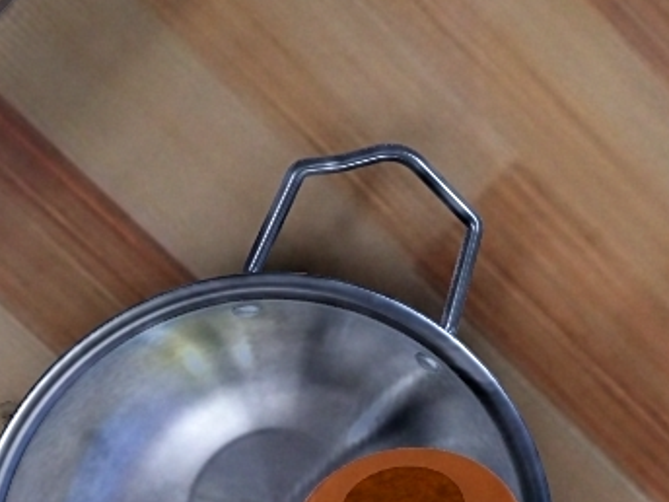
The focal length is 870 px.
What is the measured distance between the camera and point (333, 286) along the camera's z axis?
0.459ft

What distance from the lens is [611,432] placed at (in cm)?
17.4

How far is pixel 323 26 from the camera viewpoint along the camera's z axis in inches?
6.52

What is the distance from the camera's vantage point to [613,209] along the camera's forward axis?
170mm

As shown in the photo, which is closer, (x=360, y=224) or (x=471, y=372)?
(x=471, y=372)

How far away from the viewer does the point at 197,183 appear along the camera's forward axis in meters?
0.167

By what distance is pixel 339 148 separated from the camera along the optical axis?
0.167 metres

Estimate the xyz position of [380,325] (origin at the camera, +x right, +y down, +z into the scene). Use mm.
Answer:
(8, 13, 147)

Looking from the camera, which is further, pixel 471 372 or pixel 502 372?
pixel 502 372

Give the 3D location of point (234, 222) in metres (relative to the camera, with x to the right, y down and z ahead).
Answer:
(-0.019, -0.005, 0.168)

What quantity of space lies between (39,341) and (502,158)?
0.096 metres

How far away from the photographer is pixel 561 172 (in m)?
0.169

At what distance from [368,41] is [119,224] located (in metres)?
0.059

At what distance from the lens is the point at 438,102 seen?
16.7 cm

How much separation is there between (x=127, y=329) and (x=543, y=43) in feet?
0.311

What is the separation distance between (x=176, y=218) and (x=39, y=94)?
0.113ft

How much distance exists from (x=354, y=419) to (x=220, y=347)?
3.1cm

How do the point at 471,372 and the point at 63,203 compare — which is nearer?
the point at 471,372

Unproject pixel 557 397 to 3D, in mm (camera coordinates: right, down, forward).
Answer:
(45, 29, 173)

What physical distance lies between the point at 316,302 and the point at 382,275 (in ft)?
0.101

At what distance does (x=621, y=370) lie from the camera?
0.566 ft
